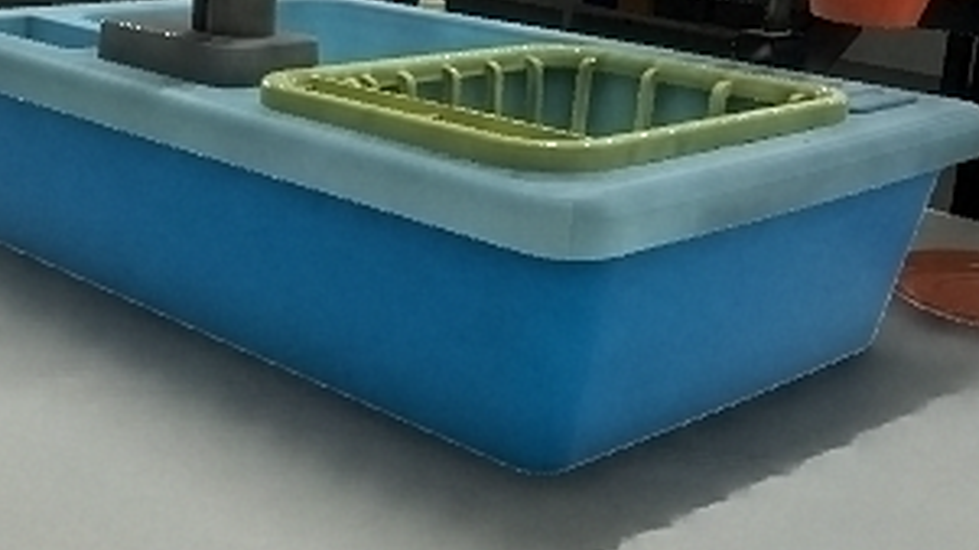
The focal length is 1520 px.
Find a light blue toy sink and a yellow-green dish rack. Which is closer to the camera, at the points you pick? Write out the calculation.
Light blue toy sink: pixel (180, 60), depth: about 55.1 cm
Yellow-green dish rack: pixel (489, 138), depth: about 43.5 cm
Comparison: 43.5 < 55.1
Closer: yellow-green dish rack
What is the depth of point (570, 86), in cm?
62.6
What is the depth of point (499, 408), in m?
0.462
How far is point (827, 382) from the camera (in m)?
0.560
